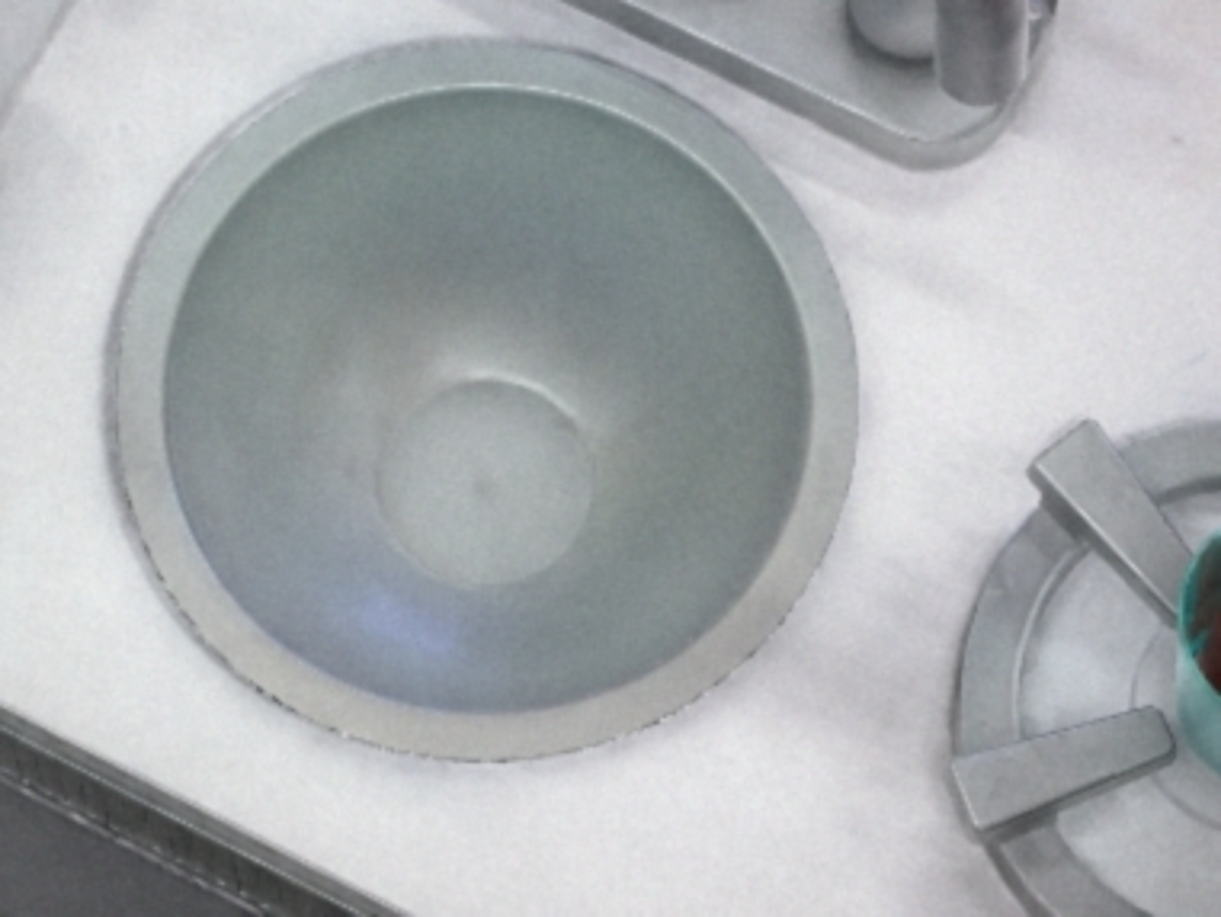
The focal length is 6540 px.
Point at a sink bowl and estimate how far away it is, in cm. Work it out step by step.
Pixel: (431, 440)
Edge pixels: (116, 403), (858, 403)
Size in pixels = 858 − 116 = 742 px
Real size ≈ 16.4 cm
Depth = focal length × real size ÷ size in pixels = 6540 × 16.4 ÷ 742 = 144.5 cm
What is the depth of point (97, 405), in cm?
145.1
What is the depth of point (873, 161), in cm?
146.2
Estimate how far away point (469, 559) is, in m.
1.500
